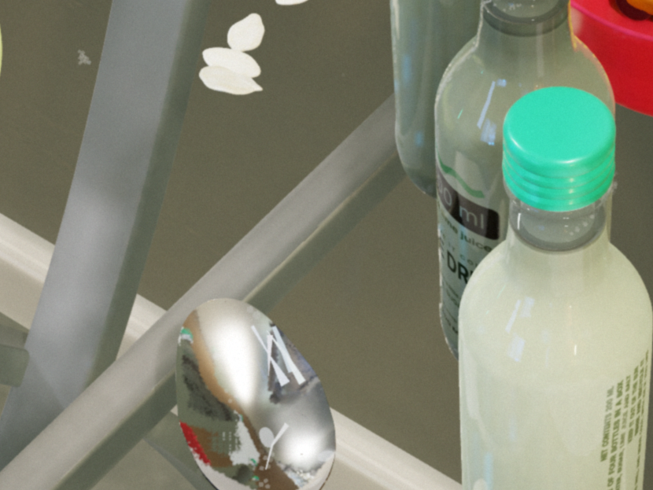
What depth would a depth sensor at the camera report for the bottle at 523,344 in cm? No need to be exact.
About 62 centimeters.

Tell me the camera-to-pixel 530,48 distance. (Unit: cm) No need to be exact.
Roughly 66 centimeters from the viewpoint.

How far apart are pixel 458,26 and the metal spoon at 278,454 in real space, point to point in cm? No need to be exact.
Somewhere around 13 centimeters.

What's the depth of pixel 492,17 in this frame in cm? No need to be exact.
Approximately 65 centimeters.

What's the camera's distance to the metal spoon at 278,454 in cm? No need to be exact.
It's roughly 73 centimeters from the lens.

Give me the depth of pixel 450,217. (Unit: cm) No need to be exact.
About 70 centimeters.

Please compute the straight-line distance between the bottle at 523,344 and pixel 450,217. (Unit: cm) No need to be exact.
Estimated: 9 centimeters.

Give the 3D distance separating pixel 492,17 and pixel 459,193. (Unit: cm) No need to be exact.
Just about 6 centimeters.

